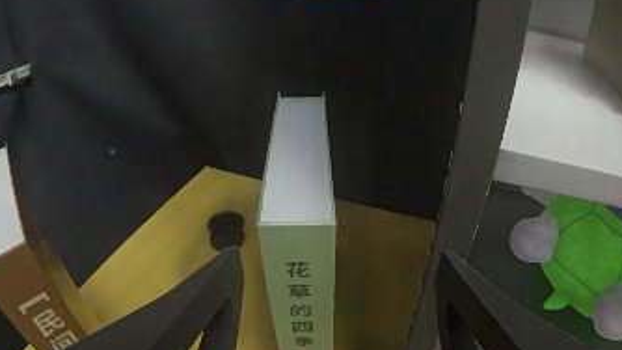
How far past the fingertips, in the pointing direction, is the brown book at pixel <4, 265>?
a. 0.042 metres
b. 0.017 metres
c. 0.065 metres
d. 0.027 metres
d
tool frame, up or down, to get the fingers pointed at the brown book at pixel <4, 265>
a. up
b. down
b
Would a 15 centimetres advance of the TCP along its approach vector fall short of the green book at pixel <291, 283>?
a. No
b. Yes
a
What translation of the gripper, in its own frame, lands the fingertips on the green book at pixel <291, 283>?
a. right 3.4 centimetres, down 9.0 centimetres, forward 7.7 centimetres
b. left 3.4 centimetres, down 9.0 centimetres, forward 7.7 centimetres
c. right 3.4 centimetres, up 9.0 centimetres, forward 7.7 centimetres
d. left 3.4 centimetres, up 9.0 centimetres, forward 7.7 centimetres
b
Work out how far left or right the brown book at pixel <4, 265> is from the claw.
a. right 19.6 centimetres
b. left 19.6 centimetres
b
